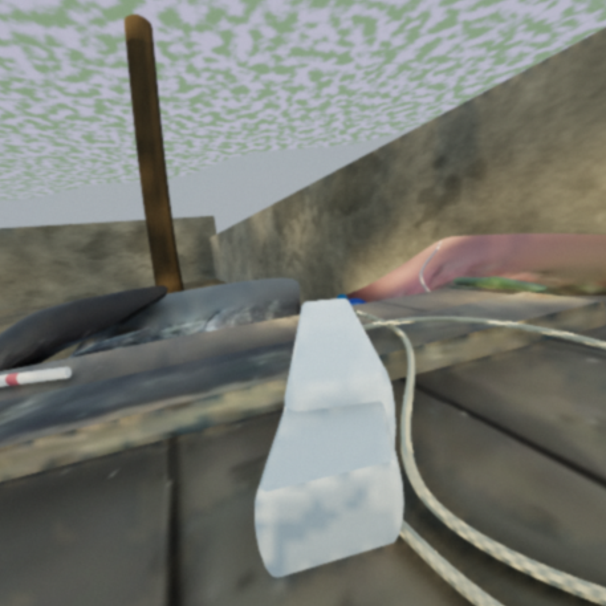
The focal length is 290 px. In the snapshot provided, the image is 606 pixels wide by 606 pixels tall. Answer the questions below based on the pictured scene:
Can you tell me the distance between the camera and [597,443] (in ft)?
0.388

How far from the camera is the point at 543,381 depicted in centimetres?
17.0

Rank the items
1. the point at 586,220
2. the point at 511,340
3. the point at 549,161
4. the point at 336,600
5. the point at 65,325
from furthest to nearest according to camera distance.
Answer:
the point at 549,161 > the point at 586,220 > the point at 65,325 > the point at 511,340 > the point at 336,600

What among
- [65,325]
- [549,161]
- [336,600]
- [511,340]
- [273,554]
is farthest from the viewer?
[549,161]

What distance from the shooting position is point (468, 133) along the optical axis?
4.138 ft

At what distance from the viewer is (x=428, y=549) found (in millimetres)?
71

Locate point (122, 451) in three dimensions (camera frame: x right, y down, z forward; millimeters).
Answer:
(-87, 73, 124)

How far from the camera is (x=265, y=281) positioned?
2.720 ft

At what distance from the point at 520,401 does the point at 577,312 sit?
0.480 ft

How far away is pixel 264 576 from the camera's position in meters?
0.070

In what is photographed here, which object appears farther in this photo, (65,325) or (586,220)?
(586,220)

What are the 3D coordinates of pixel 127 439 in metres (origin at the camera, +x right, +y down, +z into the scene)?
(-0.085, 0.068, 0.126)

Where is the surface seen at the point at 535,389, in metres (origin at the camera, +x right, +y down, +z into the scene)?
(0.120, 0.051, 0.162)

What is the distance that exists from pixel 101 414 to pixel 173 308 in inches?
20.12

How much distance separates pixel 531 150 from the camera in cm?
107.8

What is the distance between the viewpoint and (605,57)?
0.914m

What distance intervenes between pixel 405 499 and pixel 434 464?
22mm

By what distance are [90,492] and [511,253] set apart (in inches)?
30.60

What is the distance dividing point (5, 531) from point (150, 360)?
0.169m

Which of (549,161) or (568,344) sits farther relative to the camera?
(549,161)

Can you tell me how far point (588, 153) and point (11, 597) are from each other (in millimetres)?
1326

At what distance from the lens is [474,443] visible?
121mm

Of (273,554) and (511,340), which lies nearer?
(273,554)
